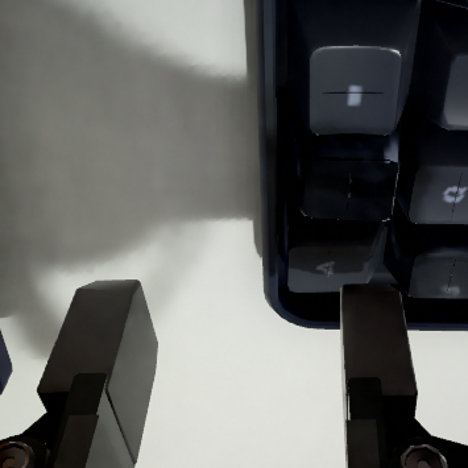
[request] Depth of the keycap at pixel 363,82 from the viewer?
1. 12.7 centimetres 2. 6.2 centimetres 3. 18.1 centimetres 4. 8.9 centimetres
[reply] 4
[request] Please say whether the keycap at pixel 363,82 lies to the right of the robot's hand.
1. Yes 2. No
[reply] 1
[request] Distance the end effector must still advance to draw level with the surface at 186,195?
[reply] 2.7 centimetres
[request] Sideways, where's the surface at 336,230 compared to the fingertips?
[reply] right by 1.4 centimetres
